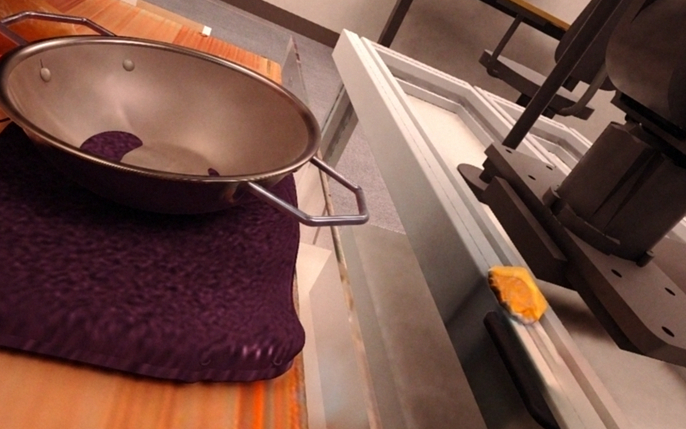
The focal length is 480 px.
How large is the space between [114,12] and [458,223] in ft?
0.877

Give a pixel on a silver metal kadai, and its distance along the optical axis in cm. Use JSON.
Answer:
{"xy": [67, 96], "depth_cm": 16.6}

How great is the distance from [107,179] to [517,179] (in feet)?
0.900

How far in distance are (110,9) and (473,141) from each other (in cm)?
45.4

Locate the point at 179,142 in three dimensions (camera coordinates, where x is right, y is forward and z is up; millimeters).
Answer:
(-66, 191, 29)

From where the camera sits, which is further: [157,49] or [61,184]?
[157,49]

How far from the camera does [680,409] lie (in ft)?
1.022

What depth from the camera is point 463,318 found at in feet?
0.840

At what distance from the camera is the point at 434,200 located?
31.6 centimetres

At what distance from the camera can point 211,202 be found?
13.7cm

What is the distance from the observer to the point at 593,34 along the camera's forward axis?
40.0cm

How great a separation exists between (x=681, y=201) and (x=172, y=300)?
0.263 metres

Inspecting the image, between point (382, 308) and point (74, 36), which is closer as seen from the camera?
point (74, 36)

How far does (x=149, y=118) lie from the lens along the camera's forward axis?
189mm

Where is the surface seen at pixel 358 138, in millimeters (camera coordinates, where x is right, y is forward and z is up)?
(64, 2000, 318)

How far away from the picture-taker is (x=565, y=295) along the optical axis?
1.225 feet

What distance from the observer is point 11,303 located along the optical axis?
10.6 centimetres

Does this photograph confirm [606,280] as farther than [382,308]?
No
